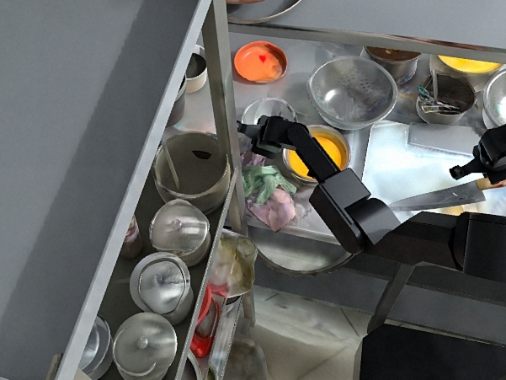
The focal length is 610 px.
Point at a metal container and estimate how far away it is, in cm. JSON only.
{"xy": [178, 217], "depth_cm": 115.7}
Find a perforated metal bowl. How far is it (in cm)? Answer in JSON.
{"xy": [360, 98], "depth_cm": 174.0}
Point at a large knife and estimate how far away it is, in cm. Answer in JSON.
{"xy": [460, 193], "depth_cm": 151.1}
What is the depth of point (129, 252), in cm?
119.3
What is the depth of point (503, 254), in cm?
95.7
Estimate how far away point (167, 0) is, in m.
0.81
